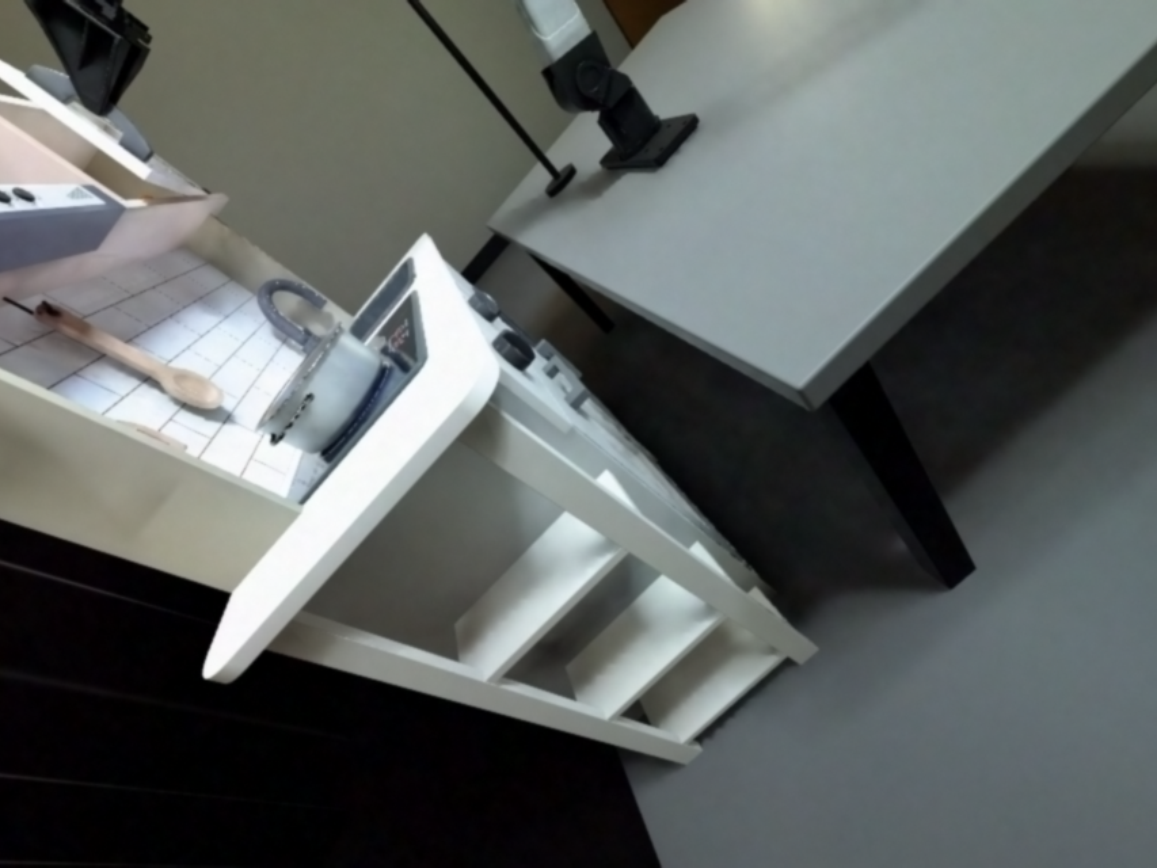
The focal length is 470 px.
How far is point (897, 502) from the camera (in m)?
0.40
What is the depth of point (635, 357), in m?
1.20
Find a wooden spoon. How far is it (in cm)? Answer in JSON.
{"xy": [190, 391], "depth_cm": 46.3}
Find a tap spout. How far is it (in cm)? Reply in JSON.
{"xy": [281, 327], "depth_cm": 70.2}
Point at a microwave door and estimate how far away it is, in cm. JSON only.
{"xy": [37, 83], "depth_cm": 44.6}
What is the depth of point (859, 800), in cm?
47.4
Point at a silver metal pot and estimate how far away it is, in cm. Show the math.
Pixel: (341, 389)
Opposite edges: (285, 443), (364, 344)
Size in the image = √((364 − 285)² + (443 − 344)²) = 127 px
Real size ≈ 10.7 cm
Depth = focal length × real size ÷ size in the image = 470 × 10.7 ÷ 127 = 39.6 cm
